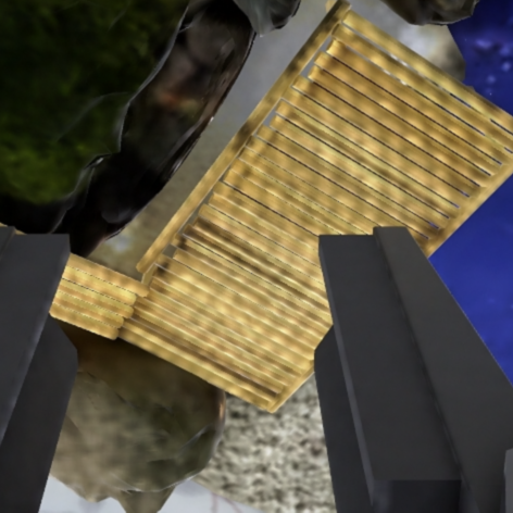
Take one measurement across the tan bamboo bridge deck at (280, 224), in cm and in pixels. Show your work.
Physical size ≈ 9.8 cm
Edges: (152, 353), (437, 67)
Apparent size = √((437 − 152)² + (353 − 67)²) = 404 px
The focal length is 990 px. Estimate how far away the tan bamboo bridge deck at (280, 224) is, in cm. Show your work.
Distance from the camera = focal length × physical size / apparent size = 990 × 9.8 / 404 = 24.0 cm
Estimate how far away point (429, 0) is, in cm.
22.6
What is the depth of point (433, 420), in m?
0.093
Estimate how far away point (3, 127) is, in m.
0.211
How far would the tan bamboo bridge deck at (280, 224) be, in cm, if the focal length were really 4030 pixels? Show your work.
Distance from the camera = focal length × physical size / apparent size = 4030 × 9.8 / 404 = 97.8 cm
